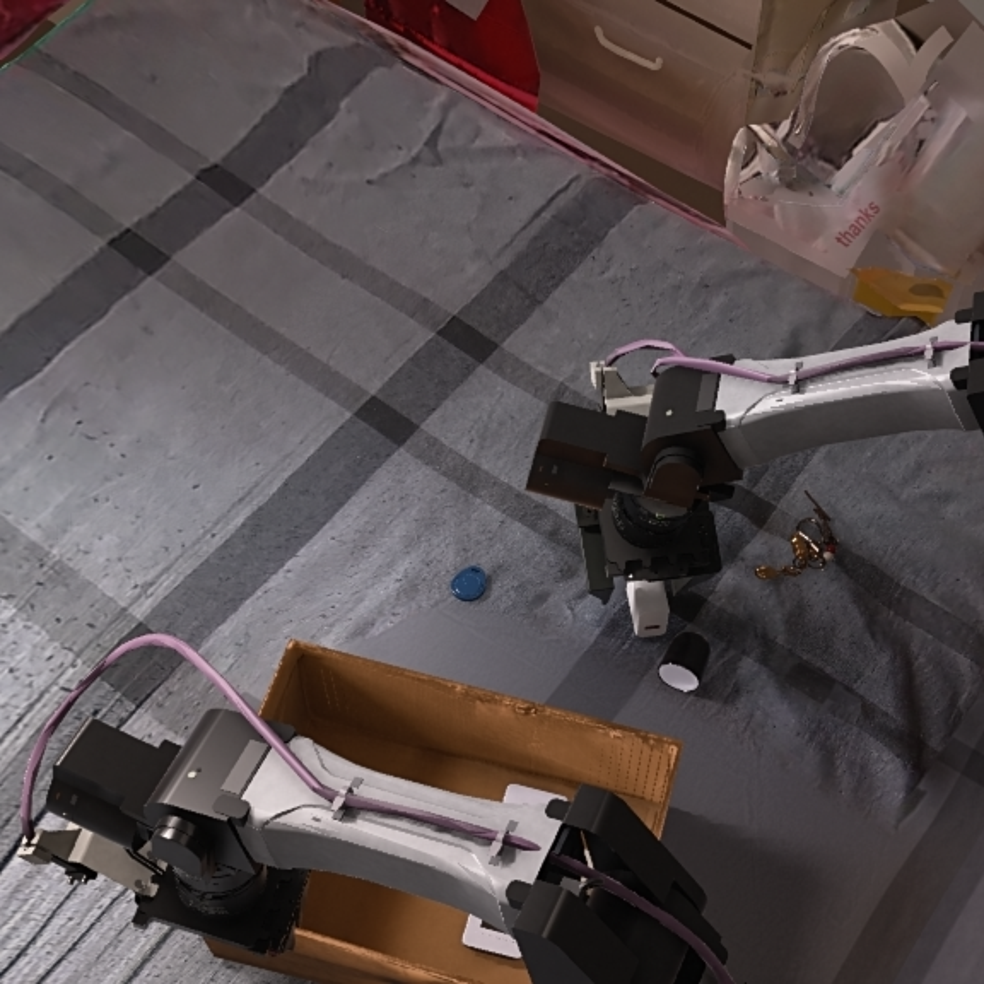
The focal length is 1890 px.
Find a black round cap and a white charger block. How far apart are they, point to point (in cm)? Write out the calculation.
Black round cap: at (677, 661), depth ≈ 151.1 cm
White charger block: at (653, 610), depth ≈ 153.6 cm
Gap in the image plane ≈ 4.4 cm
Depth gap = 153.6 − 151.1 = 2.5 cm
Total distance = √(gap in the image plane² + depth gap²) = √(4.4² + 2.5²) = 5.1 cm
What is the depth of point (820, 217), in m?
2.100
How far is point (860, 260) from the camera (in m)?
2.123
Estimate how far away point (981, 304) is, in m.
1.242
